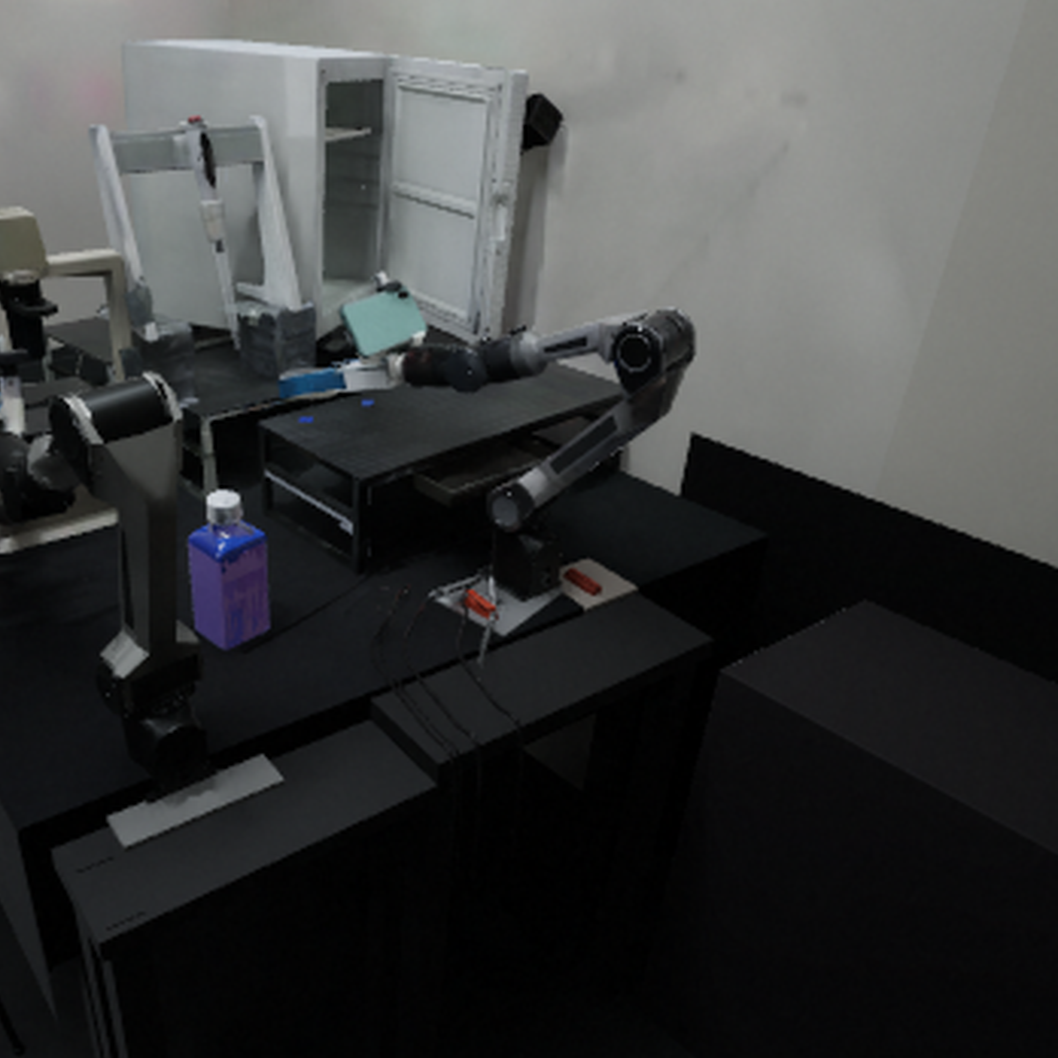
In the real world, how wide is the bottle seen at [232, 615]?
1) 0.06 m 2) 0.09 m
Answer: 2
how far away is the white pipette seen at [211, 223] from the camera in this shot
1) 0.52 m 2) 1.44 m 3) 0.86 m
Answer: 2
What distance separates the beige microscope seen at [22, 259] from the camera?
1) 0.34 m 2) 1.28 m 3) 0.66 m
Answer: 2
